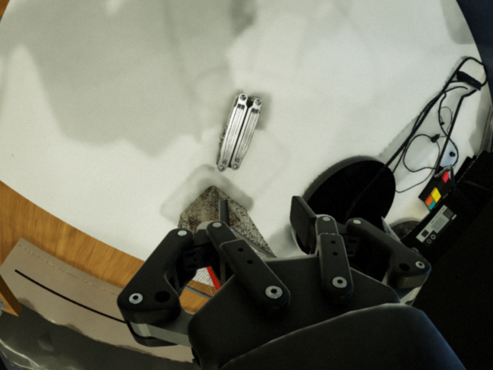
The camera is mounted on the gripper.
In the left-right direction, how far is the black cable at (467, 203) from the fingers in meters? Number only. Positive means right.
0.316
Is the spot at pixel (403, 108) at a distance of less than 0.2 m from the tips of the gripper fingers? Write 1 for yes and 0 for no.
0
Along the gripper frame's vertical axis, how far is the black cable at (467, 203) from where the gripper points in meters? Number only. Count up as positive.
-0.020
Gripper needs to face the spot at pixel (24, 75). What's the shift across and up/down in meters? Number only. Use signs: + is right and up.
[-0.287, 0.142]
